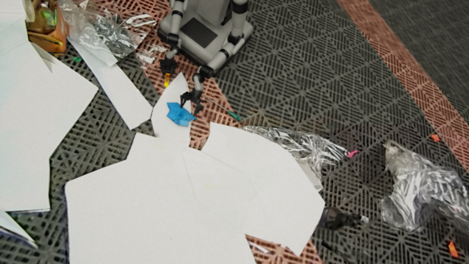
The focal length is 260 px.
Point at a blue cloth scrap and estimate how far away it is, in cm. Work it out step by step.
Position in the image: (182, 114)
Edge pixels: (167, 105), (188, 123)
Apparent span = √((188 − 167)² + (123 − 105)²) = 28 px
Actual span ≈ 17.3 cm
Depth = focal length × actual span / apparent span = 260 × 17.3 / 28 = 160.6 cm
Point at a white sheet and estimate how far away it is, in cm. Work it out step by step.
Position in the image: (255, 194)
Edge pixels: (201, 148), (316, 226)
Apparent span = √((316 − 201)² + (226 − 148)²) = 139 px
Actual span ≈ 78.9 cm
Depth = focal length × actual span / apparent span = 260 × 78.9 / 139 = 147.6 cm
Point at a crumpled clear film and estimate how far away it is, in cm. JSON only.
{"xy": [314, 143], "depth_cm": 181.5}
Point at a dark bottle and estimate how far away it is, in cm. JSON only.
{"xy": [330, 219], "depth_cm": 146.6}
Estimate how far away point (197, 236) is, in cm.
139.3
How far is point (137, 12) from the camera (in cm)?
173.4
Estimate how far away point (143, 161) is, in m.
1.464
